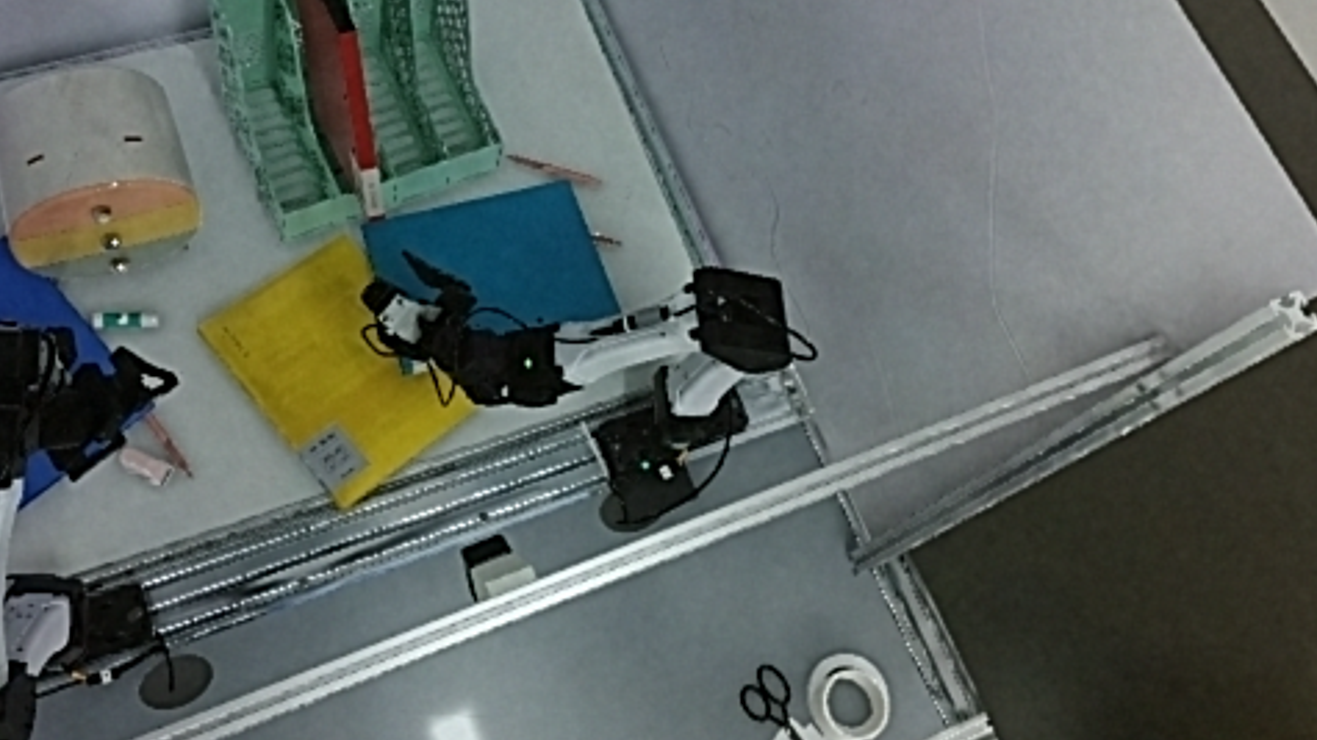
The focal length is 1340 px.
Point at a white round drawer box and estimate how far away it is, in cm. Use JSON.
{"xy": [117, 159], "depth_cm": 158.3}
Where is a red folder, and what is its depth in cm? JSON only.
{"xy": [325, 40], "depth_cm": 162.9}
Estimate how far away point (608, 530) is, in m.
1.746
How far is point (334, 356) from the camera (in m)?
1.774
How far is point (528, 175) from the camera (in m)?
1.948
